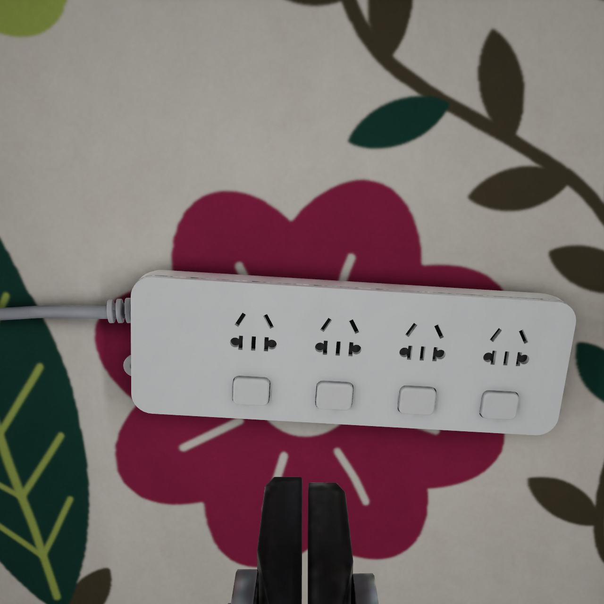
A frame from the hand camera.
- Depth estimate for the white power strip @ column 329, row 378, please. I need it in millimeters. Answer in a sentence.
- The distance from the camera to the white power strip @ column 329, row 378 comes out to 311 millimeters.
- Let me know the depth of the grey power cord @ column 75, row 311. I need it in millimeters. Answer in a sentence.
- Along the camera's viewing axis, the grey power cord @ column 75, row 311 is 318 millimeters out.
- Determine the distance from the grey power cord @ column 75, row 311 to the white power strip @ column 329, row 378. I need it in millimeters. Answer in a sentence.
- A string stretched from the grey power cord @ column 75, row 311 to the white power strip @ column 329, row 378 would measure 134 millimeters.
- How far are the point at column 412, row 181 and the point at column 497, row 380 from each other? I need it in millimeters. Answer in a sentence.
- Measured point to point, the point at column 412, row 181 and the point at column 497, row 380 are 109 millimeters apart.
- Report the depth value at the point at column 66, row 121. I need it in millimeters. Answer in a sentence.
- Along the camera's viewing axis, the point at column 66, row 121 is 306 millimeters out.
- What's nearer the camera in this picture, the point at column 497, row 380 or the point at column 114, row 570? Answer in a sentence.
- In the depth comparison of the point at column 497, row 380 and the point at column 114, row 570, the closer one is the point at column 497, row 380.
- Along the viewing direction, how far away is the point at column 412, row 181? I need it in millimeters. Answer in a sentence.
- The depth at the point at column 412, row 181 is 314 millimeters.
